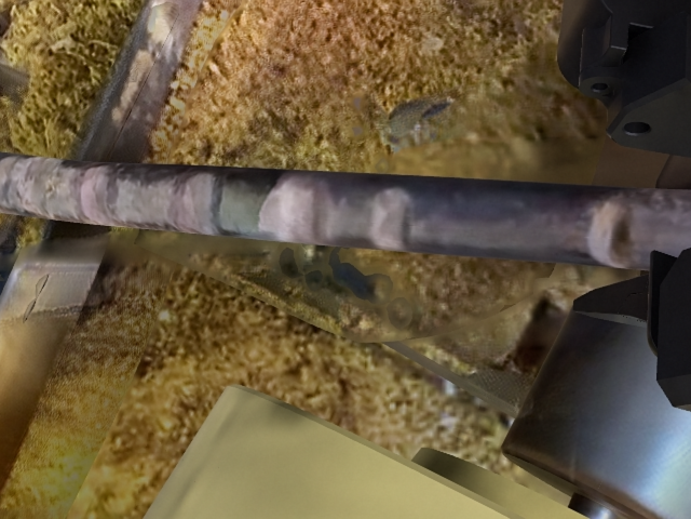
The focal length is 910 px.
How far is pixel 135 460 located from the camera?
876mm

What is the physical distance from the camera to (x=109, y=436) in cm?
89.7

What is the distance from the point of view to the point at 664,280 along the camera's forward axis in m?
0.24

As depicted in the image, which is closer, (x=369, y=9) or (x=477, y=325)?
(x=477, y=325)

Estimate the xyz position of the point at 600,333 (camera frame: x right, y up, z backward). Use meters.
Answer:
(0.104, -0.030, -0.371)

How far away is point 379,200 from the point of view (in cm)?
41.1

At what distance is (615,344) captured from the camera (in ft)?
1.19

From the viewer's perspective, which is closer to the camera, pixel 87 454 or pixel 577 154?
pixel 577 154

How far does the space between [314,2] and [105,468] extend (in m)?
0.52

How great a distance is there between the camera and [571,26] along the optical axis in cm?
21.9

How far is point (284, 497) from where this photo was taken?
28.0 cm

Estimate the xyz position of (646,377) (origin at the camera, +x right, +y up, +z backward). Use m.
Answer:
(0.117, -0.046, -0.353)

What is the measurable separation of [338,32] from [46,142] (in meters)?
0.21

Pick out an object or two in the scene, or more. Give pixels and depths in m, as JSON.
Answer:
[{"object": "mottled wooden bar", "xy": [127, 199], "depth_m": 0.487}]

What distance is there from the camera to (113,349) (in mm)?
578

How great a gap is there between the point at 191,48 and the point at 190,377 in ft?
1.29

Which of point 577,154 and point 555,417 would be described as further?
point 577,154

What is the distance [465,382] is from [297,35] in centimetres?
25.1
